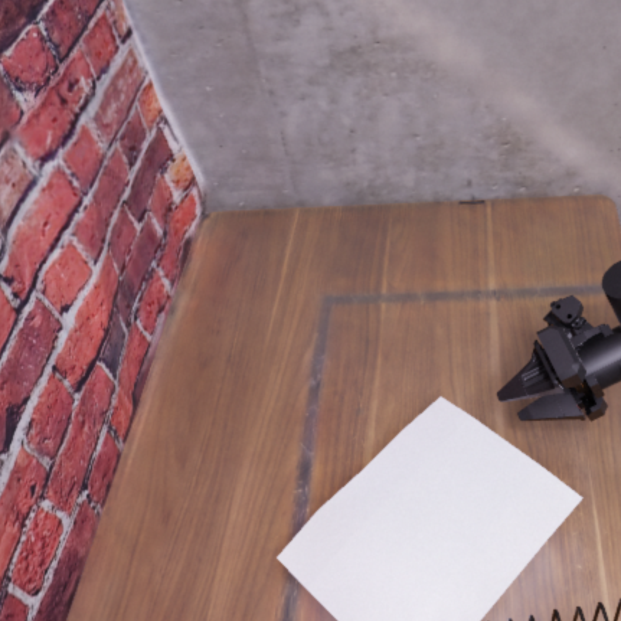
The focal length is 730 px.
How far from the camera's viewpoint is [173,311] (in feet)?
4.020

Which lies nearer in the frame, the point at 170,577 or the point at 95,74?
the point at 170,577

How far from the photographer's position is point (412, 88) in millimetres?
1132

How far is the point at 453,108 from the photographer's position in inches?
45.19

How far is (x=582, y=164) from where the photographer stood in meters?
1.189

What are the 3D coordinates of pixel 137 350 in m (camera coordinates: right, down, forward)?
(-0.255, 0.059, 1.150)

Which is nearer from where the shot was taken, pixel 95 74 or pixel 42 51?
pixel 42 51

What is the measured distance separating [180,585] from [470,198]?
773mm

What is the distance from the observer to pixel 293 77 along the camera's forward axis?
115.0 centimetres

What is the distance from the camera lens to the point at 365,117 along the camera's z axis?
1184 millimetres

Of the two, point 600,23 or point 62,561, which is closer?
point 62,561

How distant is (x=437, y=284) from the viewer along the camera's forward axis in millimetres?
1159

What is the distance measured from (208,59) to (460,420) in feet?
2.208

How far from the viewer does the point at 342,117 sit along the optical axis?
119.1cm

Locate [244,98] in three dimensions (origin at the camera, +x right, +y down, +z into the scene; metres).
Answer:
(-0.103, -0.341, 1.192)

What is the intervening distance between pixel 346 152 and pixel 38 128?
507mm

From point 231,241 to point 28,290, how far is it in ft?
1.552
